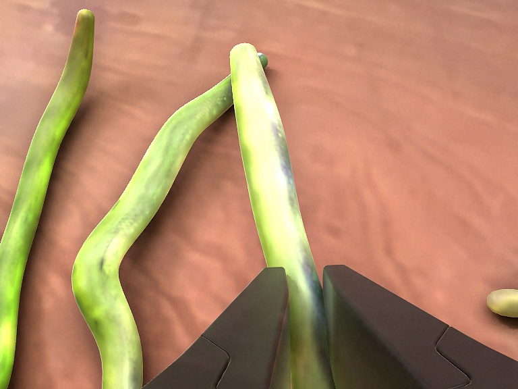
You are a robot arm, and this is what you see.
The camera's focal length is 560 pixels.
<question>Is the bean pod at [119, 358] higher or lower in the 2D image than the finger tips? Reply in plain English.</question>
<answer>The bean pod at [119, 358] is lower in the 2D image.</answer>
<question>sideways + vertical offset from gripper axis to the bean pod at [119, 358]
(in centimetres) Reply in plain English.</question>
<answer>The alignment correction needed for the bean pod at [119, 358] in the gripper's frame is 4.1 centimetres to the left and 2.6 centimetres down.</answer>
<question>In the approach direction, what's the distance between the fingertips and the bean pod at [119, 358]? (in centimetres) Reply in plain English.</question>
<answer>The along-axis distance from the fingertips to the bean pod at [119, 358] works out to 1.6 centimetres.</answer>
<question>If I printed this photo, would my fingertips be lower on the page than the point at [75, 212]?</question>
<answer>Yes.</answer>
